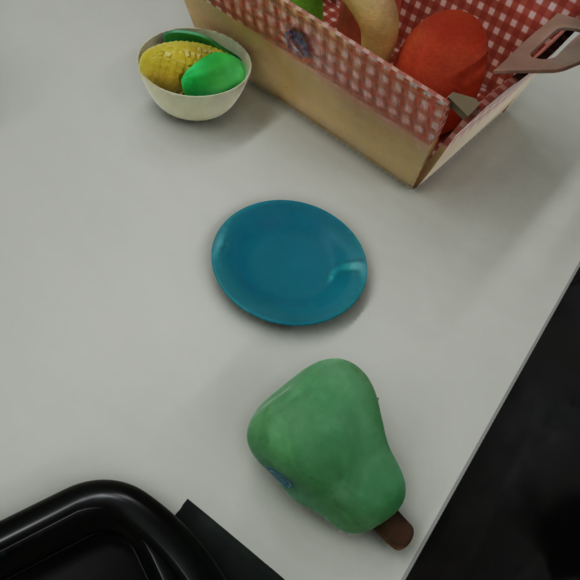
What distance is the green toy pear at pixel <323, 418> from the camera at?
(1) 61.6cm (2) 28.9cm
(2)
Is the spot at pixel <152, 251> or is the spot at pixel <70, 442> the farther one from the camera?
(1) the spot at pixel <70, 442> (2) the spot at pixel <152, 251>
(2)
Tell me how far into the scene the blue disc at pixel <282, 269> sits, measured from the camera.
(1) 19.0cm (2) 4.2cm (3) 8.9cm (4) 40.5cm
(4)
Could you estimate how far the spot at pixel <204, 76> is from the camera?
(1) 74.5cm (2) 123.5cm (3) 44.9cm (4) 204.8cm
(3)
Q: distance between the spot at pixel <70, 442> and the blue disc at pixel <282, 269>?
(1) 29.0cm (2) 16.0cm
(2)
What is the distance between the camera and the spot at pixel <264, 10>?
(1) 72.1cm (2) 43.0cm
(2)
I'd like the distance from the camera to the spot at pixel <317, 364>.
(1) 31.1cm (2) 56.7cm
(1)
